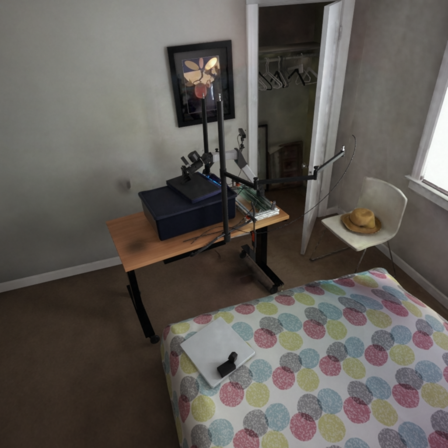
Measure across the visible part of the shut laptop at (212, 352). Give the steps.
Real size ≈ 30.6 cm
Endpoints: (195, 367), (237, 333)
Apparent size = sqrt((237 - 195)^2 + (367 - 333)^2) = 54 px
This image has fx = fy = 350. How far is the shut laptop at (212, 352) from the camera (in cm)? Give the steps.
Distance from the camera = focal length * real size / apparent size = 350 * 30.6 / 54 = 198.3 cm
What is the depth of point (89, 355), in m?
2.56
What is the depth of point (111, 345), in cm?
261.5
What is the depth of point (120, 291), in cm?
308.5
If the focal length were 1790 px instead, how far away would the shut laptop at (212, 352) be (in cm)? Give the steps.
Distance from the camera = focal length * real size / apparent size = 1790 * 30.6 / 54 = 1014.3 cm
